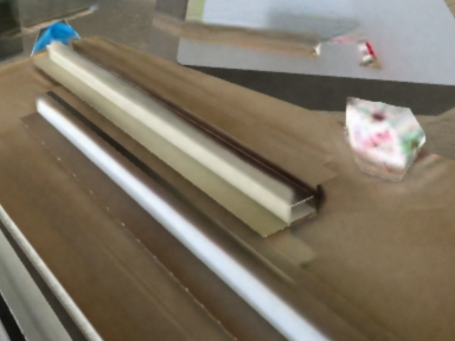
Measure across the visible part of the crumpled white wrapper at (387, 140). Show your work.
True size ≈ 5.9 cm
Opposite edges: (346, 132), (420, 148)
Size in pixels = sqrt((420 - 346)^2 + (148 - 132)^2) = 76 px
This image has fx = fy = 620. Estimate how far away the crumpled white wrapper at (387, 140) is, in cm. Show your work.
Depth = focal length * true size / size in pixels = 620 * 5.9 / 76 = 48.1 cm
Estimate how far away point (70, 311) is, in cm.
37.7
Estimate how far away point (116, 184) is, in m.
0.516
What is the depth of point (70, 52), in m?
0.806
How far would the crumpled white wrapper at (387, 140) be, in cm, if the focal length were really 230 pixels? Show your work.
Depth = focal length * true size / size in pixels = 230 * 5.9 / 76 = 17.9 cm
